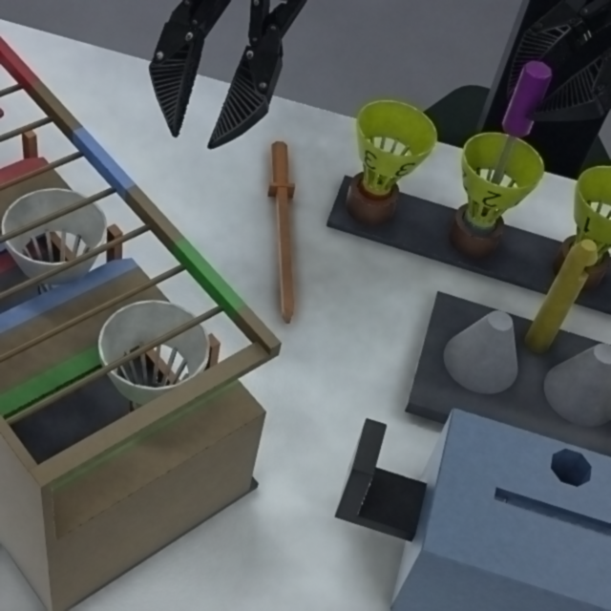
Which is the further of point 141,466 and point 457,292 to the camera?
point 457,292

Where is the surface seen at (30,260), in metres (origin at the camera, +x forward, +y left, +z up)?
(0.664, 0.171, 0.028)

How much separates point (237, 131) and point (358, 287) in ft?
0.59

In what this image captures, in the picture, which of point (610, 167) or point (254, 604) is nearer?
point (254, 604)

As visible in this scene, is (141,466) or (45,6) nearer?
(141,466)

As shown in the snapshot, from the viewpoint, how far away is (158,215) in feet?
2.12

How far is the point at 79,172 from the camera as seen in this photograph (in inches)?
35.59

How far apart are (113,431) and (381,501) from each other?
0.707ft

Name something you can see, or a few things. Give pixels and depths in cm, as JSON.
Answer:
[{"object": "orange-brown rod", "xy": [280, 159], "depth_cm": 92.8}, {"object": "yellow-green shuttlecock skirt", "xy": [406, 123], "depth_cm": 87.6}]

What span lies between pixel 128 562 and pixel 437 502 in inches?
7.88

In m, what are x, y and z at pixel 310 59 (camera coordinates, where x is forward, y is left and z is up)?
(2.265, -0.011, 0.522)

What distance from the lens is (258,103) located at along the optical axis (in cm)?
75.3

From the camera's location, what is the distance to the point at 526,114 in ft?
2.56

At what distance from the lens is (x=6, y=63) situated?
2.356 feet

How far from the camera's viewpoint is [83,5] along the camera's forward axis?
226.2cm

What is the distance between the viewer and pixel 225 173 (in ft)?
3.05

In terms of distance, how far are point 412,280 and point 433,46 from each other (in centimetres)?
158.4

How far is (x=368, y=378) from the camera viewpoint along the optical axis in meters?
0.81
